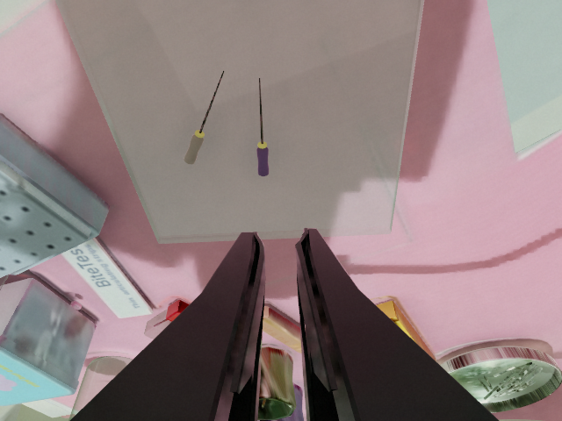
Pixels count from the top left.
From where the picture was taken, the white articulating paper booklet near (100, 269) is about 18.6 cm away.
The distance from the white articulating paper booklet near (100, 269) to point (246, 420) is 11.8 cm.
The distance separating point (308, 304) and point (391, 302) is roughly 13.7 cm.
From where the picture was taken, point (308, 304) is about 7.7 cm away.
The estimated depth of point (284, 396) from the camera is 21.8 cm.
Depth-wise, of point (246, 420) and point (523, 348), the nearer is point (246, 420).
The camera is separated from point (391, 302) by 20.3 cm.
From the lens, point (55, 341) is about 19.2 cm away.
